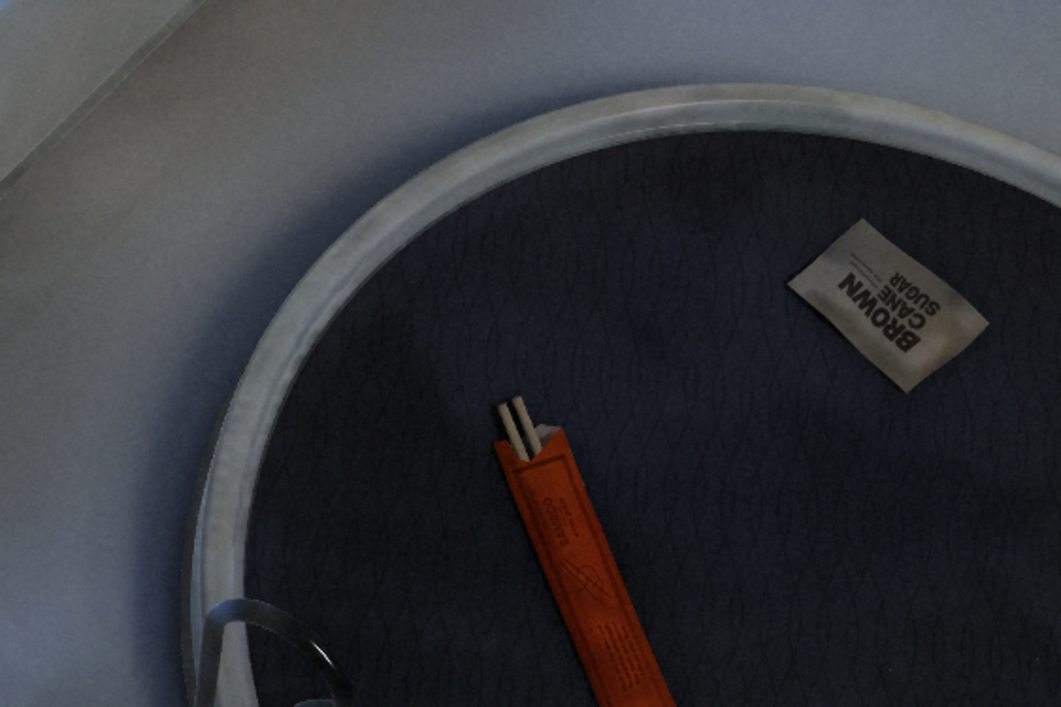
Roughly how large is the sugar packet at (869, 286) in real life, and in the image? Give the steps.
Physical size: about 6.2 cm
Edge pixels: (827, 247), (949, 360)
Apparent size = sqrt((949 - 827)^2 + (360 - 247)^2) = 166 px
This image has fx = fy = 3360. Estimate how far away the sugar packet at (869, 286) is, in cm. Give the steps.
Depth = focal length * physical size / apparent size = 3360 * 6.2 / 166 = 125.5 cm
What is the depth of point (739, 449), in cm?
118.2
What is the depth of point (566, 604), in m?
1.130
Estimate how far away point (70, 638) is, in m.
1.110
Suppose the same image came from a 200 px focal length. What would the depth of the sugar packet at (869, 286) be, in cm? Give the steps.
Depth = focal length * physical size / apparent size = 200 * 6.2 / 166 = 7.5 cm
